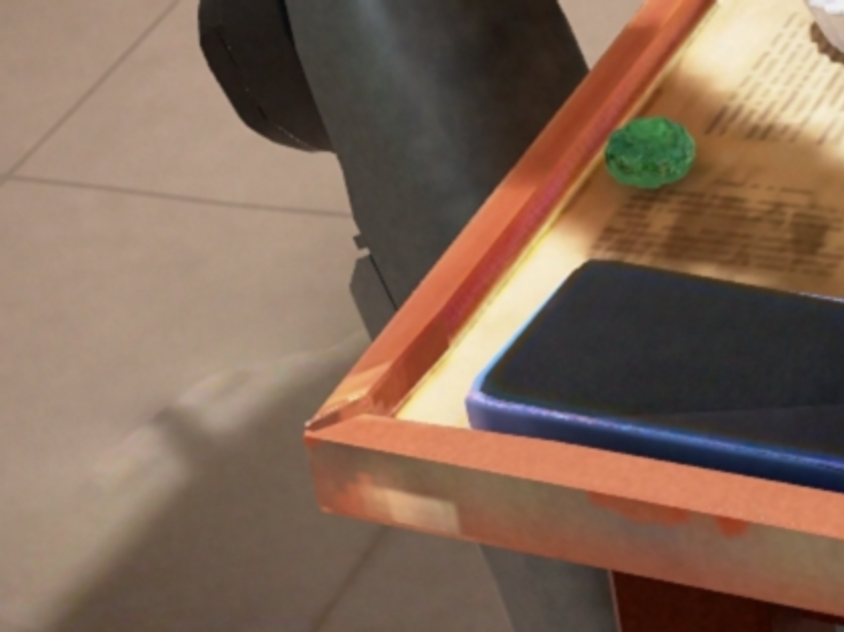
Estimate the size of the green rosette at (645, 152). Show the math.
Actual size ≈ 2.5 cm
Edges: (604, 152), (694, 152)
Size in the image = 694 - 604 = 90 px
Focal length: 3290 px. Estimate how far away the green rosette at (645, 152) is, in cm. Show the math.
Depth = focal length · actual size / size in the image = 3290 · 2.5 / 90 = 91.4 cm
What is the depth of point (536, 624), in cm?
119.5
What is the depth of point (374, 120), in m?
1.121
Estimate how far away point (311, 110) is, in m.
1.156
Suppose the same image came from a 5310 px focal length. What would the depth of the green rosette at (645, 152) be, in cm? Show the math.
Depth = focal length · actual size / size in the image = 5310 · 2.5 / 90 = 147.5 cm
